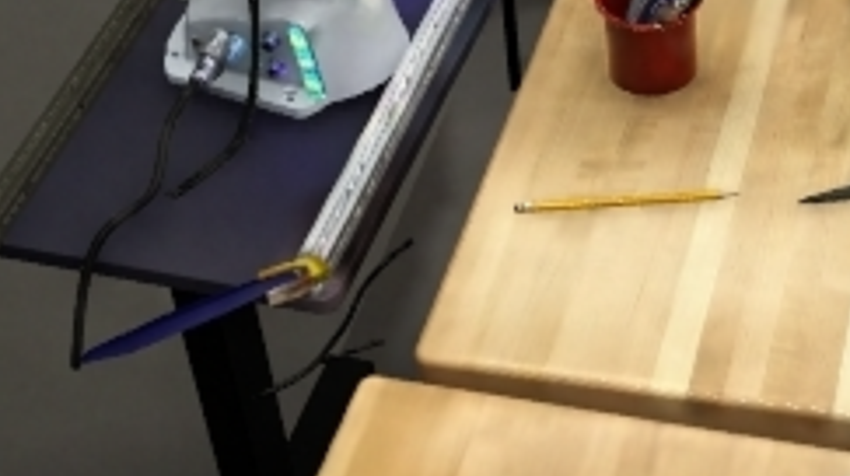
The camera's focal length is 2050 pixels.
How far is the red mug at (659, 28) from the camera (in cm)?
169.1
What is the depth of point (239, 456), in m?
2.278
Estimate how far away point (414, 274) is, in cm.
285.2
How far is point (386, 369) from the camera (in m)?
2.720
